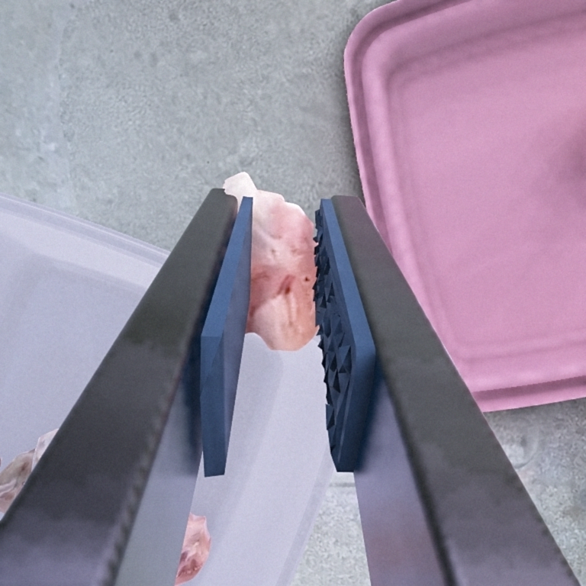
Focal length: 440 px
**Which has the lower depth value, point [291, 243] or point [121, 106]?**
Point [291, 243]

**What distance separates point [291, 243] from point [547, 330]? A rough figure will do.**
16 cm

**Could you estimate how far point [509, 134] is from the camera? A rough figure will do.**
19 cm

**I'd like the distance from the camera to point [436, 59]. A rough figure will do.**
19 cm

**In this picture, how far from the camera is point [199, 71]? A rough figure will do.**
19 cm

**How far away from the viewer does point [547, 330] sit? A rough figure will do.**
19 cm

